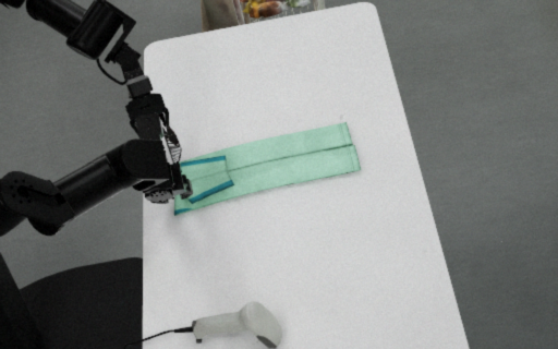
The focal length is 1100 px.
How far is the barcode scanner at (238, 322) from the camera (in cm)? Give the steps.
True size: about 16.0 cm
Edge pixels: (196, 320), (282, 326)
Size in the image = sqrt((282 - 196)^2 + (326 - 320)^2) = 86 px
Depth = focal length * true size / size in the image = 1100 * 16.0 / 86 = 204.7 cm
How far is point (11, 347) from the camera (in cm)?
262.1
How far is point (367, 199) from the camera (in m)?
2.288
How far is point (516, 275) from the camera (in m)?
3.046
